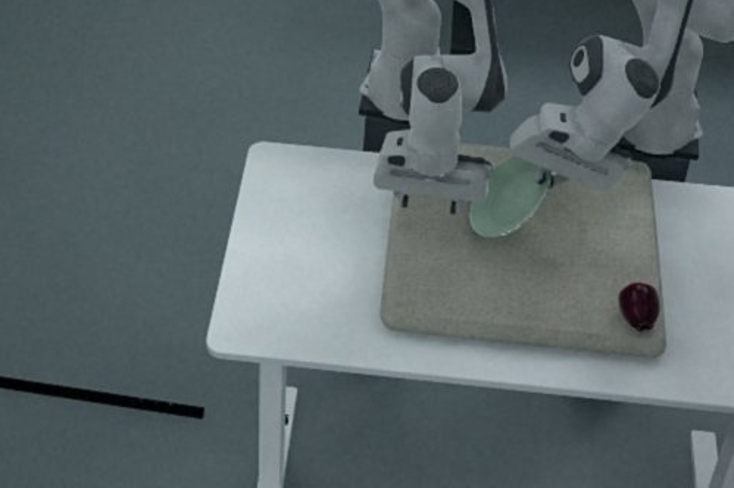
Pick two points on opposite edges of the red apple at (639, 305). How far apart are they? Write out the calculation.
Actual size ≈ 8.0 cm
Edges: (633, 282), (646, 329)
Apparent size = √((646 − 633)² + (329 − 282)²) = 49 px
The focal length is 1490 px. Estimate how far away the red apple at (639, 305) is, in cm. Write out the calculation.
Depth = focal length × actual size / apparent size = 1490 × 8.0 / 49 = 243.3 cm
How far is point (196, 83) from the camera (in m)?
4.17
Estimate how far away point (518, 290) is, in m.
2.55
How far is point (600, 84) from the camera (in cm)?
242.5
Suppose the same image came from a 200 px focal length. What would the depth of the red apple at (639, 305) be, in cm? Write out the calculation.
Depth = focal length × actual size / apparent size = 200 × 8.0 / 49 = 32.7 cm
